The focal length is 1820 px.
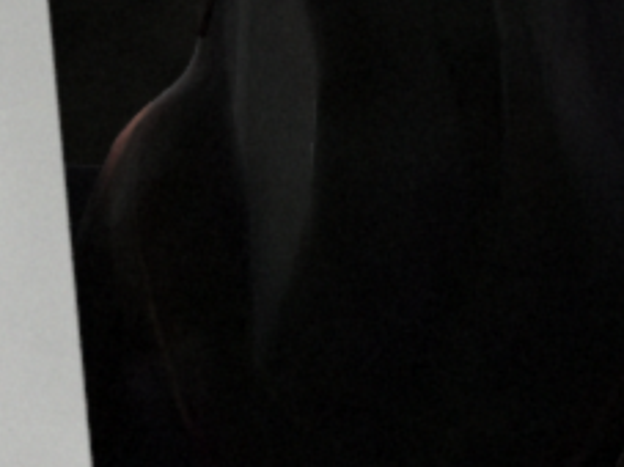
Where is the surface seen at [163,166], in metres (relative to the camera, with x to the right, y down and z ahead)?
(-0.054, -0.024, 0.663)

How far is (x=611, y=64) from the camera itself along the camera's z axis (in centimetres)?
47.4

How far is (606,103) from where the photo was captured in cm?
47.7

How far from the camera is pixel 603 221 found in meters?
0.49

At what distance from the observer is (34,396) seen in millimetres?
555

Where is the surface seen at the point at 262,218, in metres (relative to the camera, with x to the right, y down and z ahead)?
(-0.016, -0.005, 0.600)

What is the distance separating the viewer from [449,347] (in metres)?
0.56

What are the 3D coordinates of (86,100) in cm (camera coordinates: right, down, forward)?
(-20.3, -12.0, 163.1)

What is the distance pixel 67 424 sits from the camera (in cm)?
55.1

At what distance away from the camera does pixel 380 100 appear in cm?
52.0

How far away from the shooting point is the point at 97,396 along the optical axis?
686 millimetres

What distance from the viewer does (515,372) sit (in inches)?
21.52
